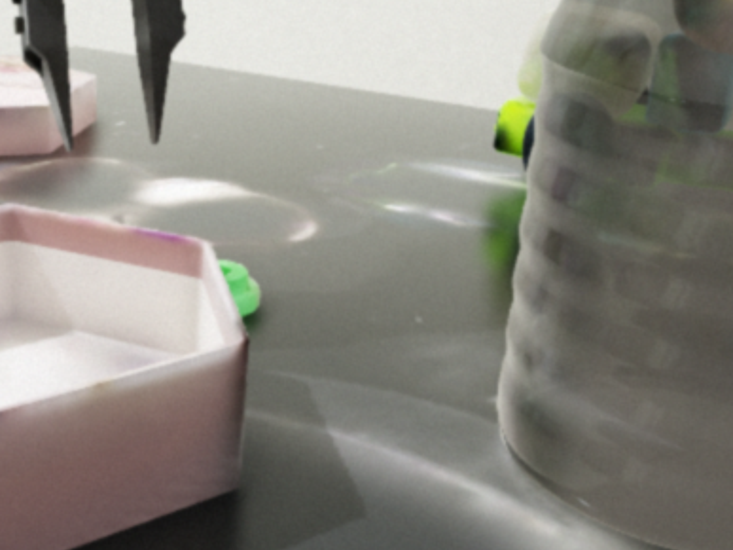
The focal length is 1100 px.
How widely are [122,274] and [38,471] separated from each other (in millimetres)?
121

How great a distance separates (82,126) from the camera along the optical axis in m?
0.629

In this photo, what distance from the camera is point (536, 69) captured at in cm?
56.8

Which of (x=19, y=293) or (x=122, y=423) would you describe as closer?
(x=122, y=423)

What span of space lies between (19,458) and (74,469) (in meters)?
0.017

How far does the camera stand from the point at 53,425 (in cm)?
24.9

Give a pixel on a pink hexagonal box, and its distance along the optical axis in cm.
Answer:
(42,387), 33.5 cm

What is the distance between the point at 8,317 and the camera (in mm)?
379

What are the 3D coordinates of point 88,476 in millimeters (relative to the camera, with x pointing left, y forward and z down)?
(68, 261, 50)

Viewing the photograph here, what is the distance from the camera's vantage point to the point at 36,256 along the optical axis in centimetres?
36.9

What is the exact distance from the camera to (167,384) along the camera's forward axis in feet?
0.884

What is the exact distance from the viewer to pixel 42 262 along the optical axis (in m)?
0.370

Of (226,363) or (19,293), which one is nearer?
(226,363)

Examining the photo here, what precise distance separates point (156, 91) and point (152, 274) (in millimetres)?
62

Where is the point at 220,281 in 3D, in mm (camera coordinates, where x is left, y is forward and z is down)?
(43, 319, 2)

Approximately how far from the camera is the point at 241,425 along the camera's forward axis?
29.3cm
